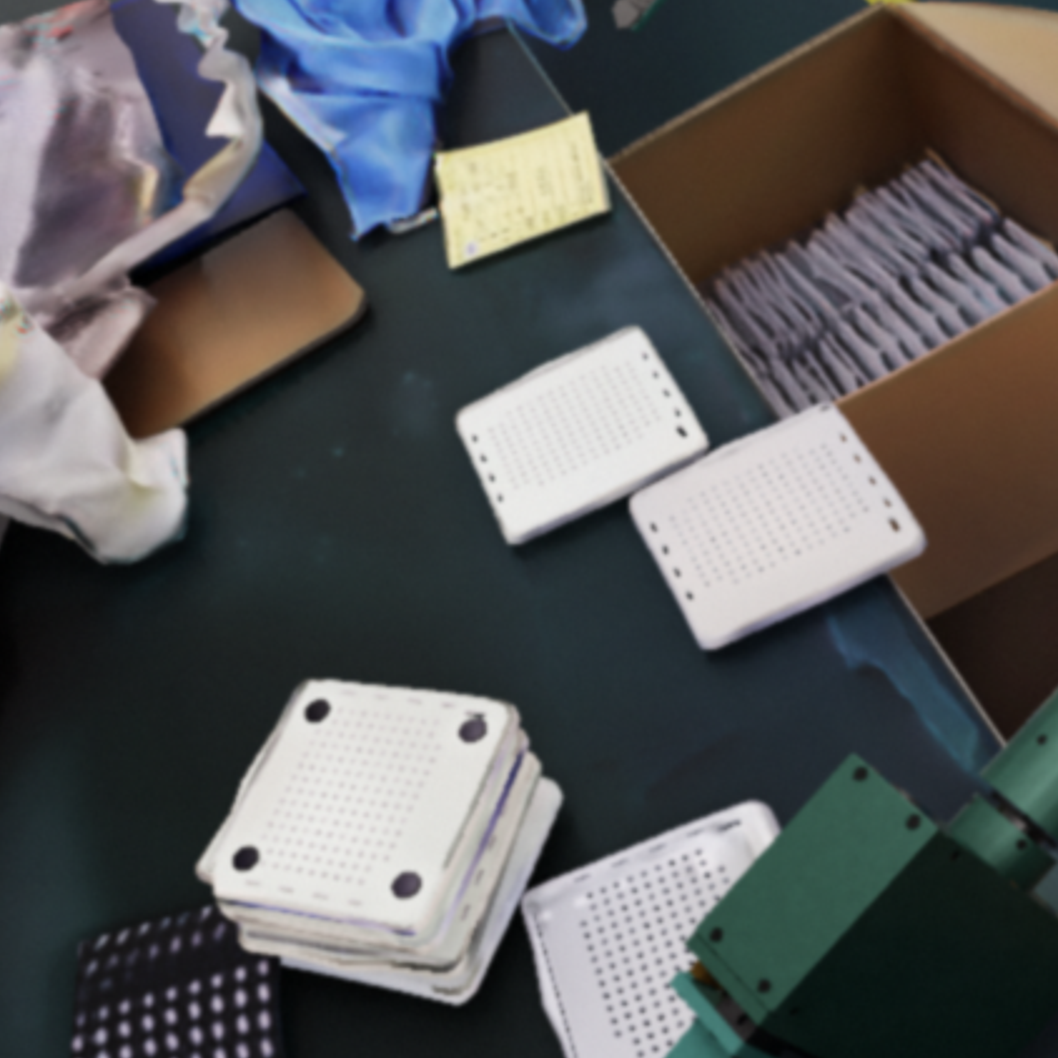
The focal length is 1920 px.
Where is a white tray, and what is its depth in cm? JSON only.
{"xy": [615, 377], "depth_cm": 105.4}
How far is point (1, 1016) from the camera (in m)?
0.959
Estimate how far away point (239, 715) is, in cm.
102.9
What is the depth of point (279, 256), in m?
1.261
